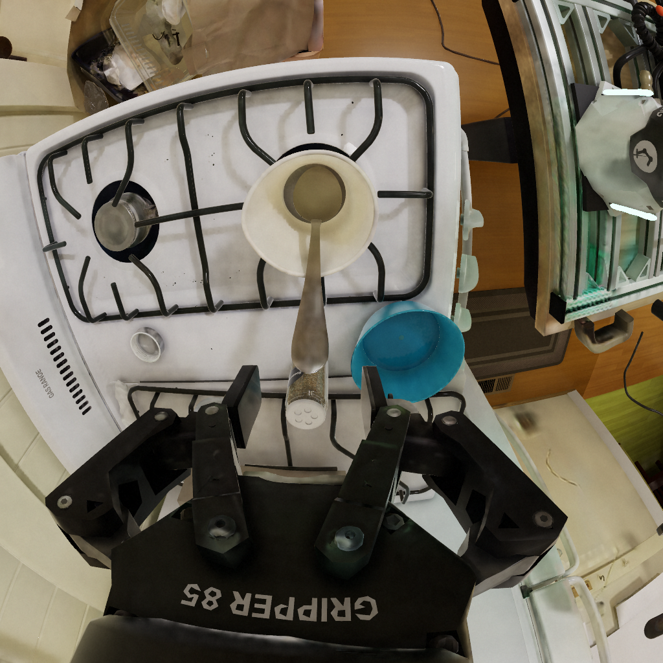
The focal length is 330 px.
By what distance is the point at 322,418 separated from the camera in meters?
0.31

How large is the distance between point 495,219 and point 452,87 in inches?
44.72

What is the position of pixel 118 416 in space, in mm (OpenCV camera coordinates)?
(-347, 139, 442)

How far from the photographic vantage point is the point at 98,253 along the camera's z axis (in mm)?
335

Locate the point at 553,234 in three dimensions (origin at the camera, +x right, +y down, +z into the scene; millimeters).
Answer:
(314, -138, 374)

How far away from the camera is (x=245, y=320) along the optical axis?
1.174 feet

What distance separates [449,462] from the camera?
0.10 m

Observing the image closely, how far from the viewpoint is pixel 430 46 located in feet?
2.77

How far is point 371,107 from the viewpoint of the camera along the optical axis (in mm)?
269

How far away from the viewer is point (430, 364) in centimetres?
37.4

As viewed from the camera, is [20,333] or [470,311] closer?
[20,333]

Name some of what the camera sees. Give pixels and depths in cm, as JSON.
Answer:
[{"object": "metal spoon", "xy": [320, 182], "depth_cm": 27.6}, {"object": "stove grate", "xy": [152, 389], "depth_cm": 37.8}, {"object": "metal jar lid", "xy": [140, 342], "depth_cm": 36.9}]

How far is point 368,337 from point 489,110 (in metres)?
1.20

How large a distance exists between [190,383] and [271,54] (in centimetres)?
54.0

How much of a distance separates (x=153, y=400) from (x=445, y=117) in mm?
460

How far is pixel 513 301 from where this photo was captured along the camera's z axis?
1372 millimetres

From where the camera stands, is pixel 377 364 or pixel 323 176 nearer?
pixel 323 176

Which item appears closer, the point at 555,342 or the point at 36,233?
the point at 36,233
